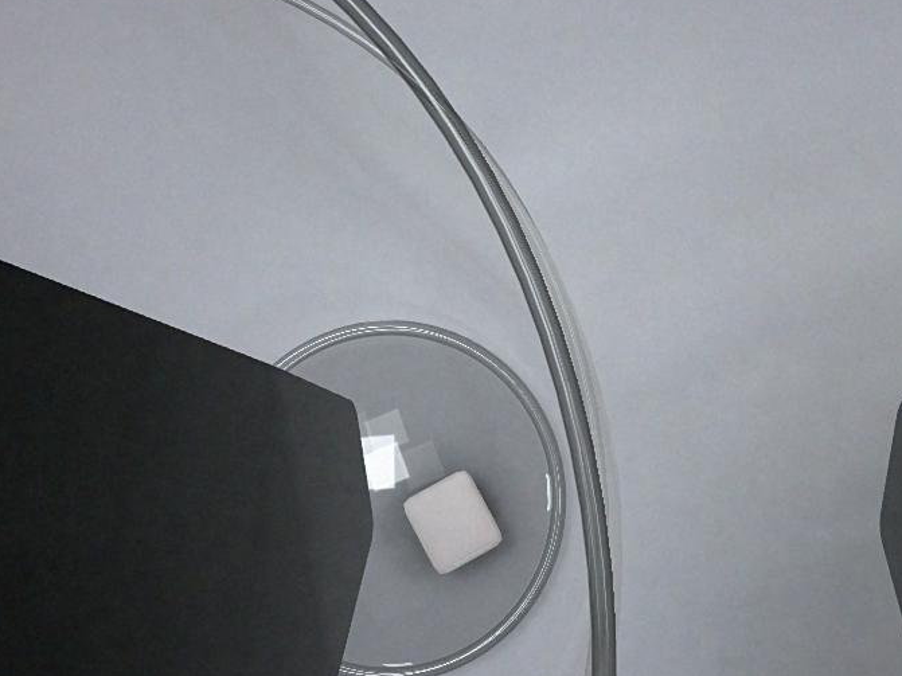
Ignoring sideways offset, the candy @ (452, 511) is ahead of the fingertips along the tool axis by 0.089 m.
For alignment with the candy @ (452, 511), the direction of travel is left.
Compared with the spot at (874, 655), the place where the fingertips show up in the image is higher.
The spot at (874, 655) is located 0.142 m from the end effector's fingertips.
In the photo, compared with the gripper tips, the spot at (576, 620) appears lower.
